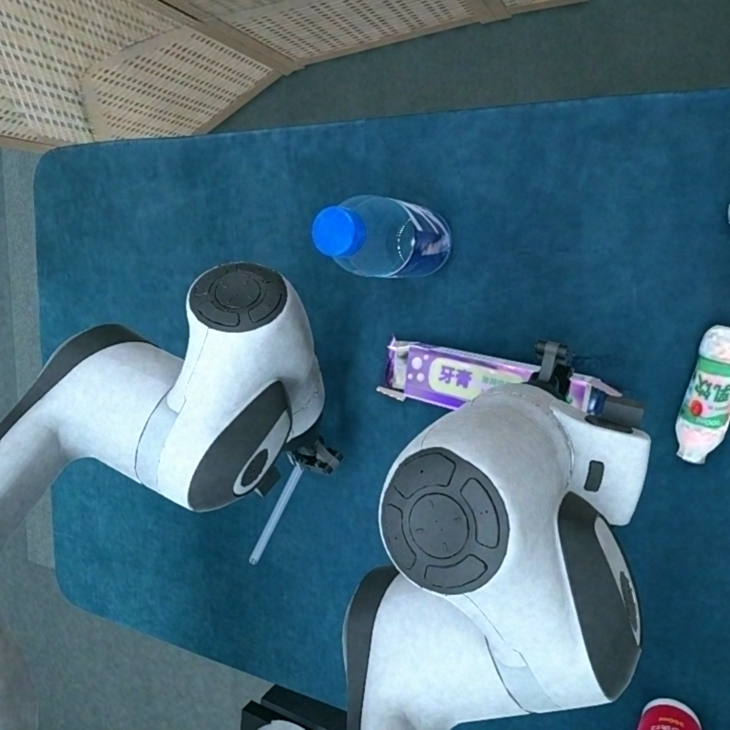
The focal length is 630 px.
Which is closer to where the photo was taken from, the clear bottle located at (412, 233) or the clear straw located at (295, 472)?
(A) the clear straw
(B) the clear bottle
(B)
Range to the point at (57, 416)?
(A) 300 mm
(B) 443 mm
(B)
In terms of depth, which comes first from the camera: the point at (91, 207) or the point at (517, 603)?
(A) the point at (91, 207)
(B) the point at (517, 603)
(B)
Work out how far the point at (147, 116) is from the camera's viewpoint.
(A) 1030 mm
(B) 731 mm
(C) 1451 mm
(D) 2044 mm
(C)
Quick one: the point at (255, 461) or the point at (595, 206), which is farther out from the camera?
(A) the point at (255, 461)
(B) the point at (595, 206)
(B)
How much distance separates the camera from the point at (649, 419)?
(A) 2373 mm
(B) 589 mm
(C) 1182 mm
(B)
